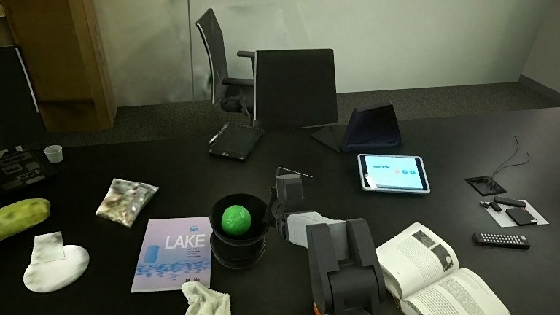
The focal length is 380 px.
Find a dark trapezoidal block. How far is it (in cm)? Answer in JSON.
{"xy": [375, 130], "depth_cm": 171.5}
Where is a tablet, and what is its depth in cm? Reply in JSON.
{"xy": [381, 169], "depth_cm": 153.6}
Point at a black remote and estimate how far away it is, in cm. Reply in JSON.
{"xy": [492, 240], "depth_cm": 127.7}
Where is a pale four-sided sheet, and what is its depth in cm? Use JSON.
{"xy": [54, 249], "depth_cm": 116.7}
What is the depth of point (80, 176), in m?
1.49
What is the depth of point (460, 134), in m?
1.93
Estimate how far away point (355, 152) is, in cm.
174.0
